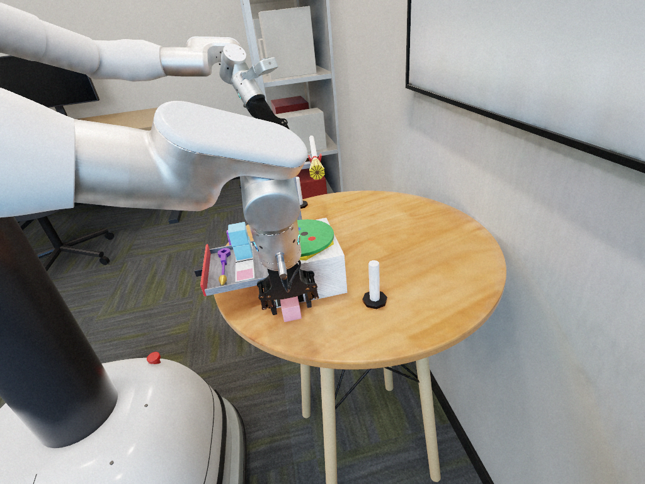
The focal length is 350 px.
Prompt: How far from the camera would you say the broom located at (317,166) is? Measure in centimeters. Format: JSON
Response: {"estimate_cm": 66.3}

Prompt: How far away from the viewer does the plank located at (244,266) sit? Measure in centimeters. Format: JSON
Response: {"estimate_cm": 62.2}

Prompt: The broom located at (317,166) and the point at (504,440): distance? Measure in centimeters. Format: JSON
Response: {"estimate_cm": 82.6}

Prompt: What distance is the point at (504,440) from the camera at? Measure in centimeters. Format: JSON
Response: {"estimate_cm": 88.8}

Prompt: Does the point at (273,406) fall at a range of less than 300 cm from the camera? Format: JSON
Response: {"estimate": true}

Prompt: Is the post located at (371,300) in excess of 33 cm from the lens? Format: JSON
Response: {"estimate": true}

